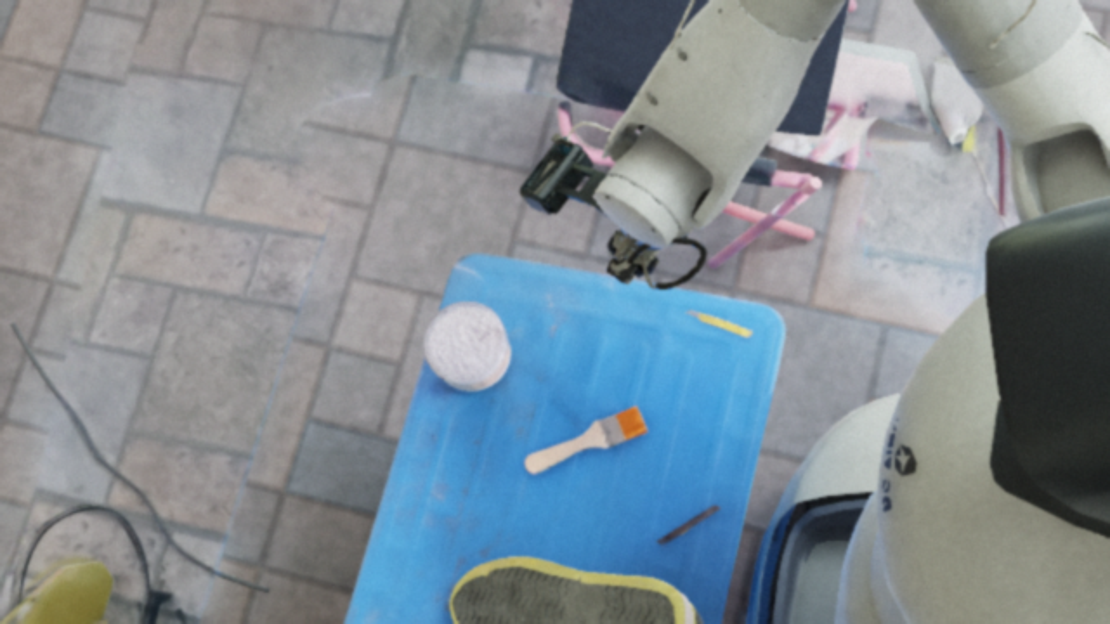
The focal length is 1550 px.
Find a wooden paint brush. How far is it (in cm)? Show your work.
Pixel: (630, 429)
Opposite edges: (524, 464), (643, 419)
Size in the image = √((643 - 524)² + (464 - 419)²) = 127 px
Real size ≈ 13.9 cm
Distance from the camera = focal length · real size / size in the image = 1550 · 13.9 / 127 = 169.6 cm
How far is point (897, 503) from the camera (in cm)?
107.2
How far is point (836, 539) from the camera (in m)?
1.914
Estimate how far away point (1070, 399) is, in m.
0.727
